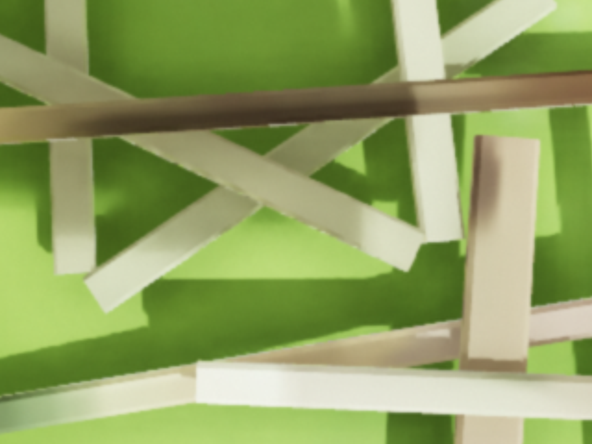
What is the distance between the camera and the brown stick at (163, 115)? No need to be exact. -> Roughly 12 centimeters.
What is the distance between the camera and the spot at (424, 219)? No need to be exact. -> Roughly 12 centimeters.
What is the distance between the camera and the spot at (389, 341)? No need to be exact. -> Roughly 12 centimeters.
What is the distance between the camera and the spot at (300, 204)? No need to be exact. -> Roughly 12 centimeters.
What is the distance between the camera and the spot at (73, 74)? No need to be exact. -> Roughly 12 centimeters.
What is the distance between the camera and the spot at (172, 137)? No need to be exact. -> Roughly 12 centimeters.
